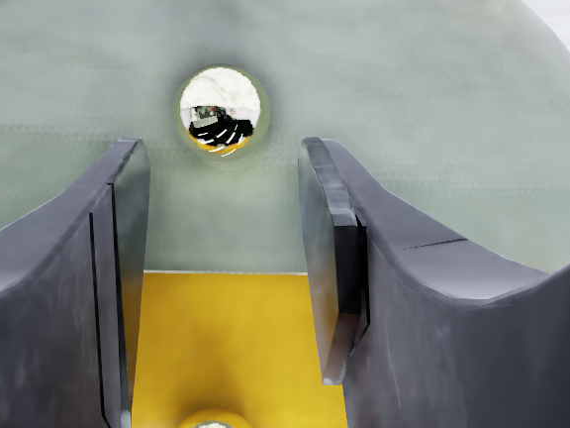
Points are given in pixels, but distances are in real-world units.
- Distance (the spot at pixel 421,344, the spot at pixel 208,70): 9.7 cm
- farther from camera (the spot at pixel 421,344 vs the spot at pixel 424,152): The spot at pixel 424,152
- camera-to-spot at pixel 130,405 distance: 12.7 cm
- the spot at pixel 123,0 depth: 17.1 cm
